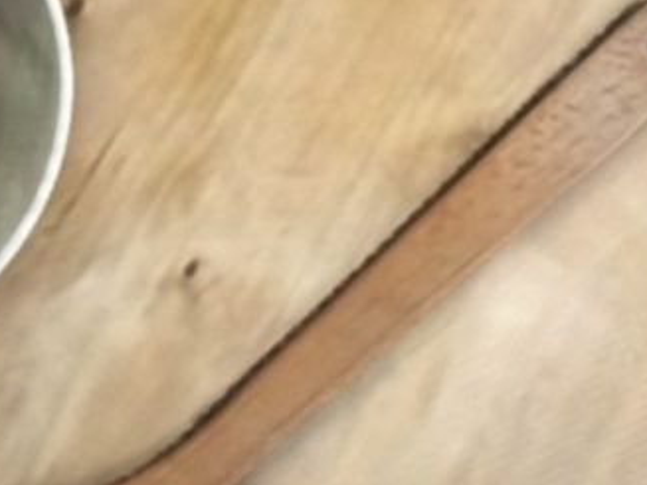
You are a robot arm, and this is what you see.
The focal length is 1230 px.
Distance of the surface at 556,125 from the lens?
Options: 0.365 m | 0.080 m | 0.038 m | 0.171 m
0.365 m
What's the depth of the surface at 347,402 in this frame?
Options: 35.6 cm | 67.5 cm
35.6 cm
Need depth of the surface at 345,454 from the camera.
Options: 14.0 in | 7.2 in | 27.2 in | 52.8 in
14.0 in
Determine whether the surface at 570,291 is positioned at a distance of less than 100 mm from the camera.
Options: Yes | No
No
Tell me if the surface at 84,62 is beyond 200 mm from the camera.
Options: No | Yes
Yes
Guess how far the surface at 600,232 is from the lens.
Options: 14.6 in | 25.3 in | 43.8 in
14.6 in
